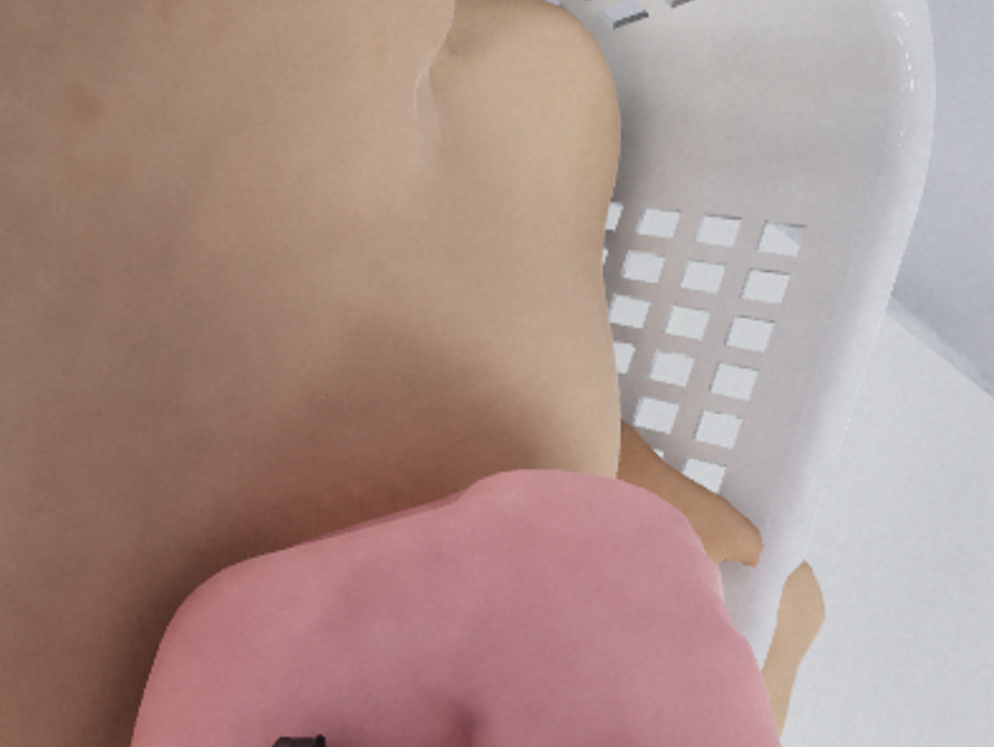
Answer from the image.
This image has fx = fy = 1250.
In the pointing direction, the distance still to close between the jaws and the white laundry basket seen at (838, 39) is 15.9 cm.
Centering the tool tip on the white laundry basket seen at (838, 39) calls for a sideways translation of 7.7 cm to the right.
